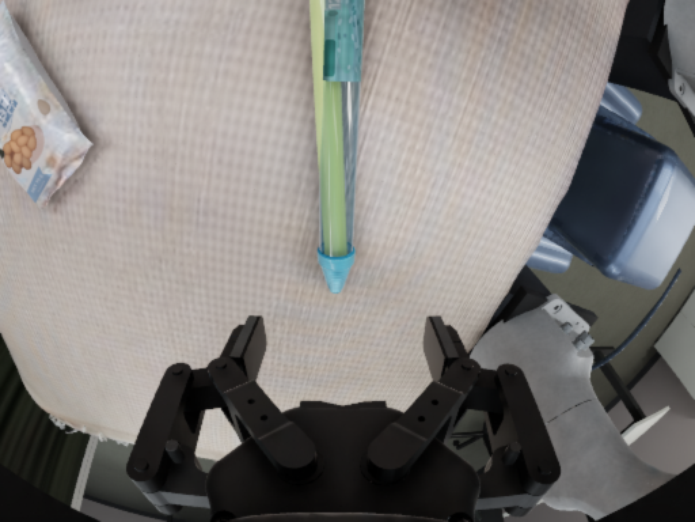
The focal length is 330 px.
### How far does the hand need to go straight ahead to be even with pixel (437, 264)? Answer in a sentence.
The approach depth from the fingertips to pixel (437, 264) is about 14.5 cm.

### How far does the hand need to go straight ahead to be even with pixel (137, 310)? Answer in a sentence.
The approach depth from the fingertips to pixel (137, 310) is about 11.3 cm.

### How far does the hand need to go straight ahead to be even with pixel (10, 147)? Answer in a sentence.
The approach depth from the fingertips to pixel (10, 147) is about 3.1 cm.

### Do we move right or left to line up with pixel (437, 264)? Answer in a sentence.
Compared with the jaws, pixel (437, 264) is off to the right.

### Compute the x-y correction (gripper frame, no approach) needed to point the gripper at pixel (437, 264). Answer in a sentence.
The sideways and vertical offset from the gripper's axis to pixel (437, 264) is 9.2 cm right and 2.6 cm down.

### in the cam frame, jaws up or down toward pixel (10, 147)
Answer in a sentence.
For the fingers to point right at pixel (10, 147), the wrist-cam view says move up.

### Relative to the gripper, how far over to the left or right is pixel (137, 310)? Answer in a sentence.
Lining my fingers up with pixel (137, 310) takes a sideways move of 22.8 cm left.

